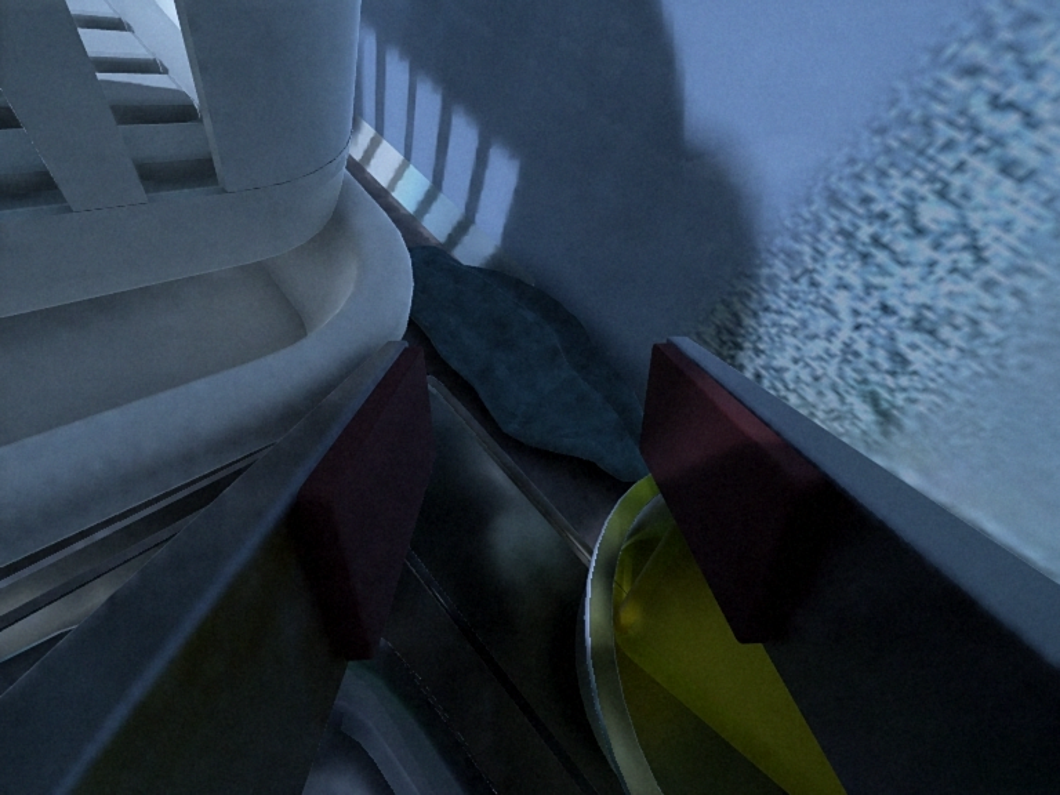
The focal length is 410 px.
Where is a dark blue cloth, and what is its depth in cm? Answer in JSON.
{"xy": [516, 326], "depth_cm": 14.4}
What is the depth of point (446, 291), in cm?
14.5
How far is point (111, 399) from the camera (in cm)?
7.8
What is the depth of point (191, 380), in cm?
8.4
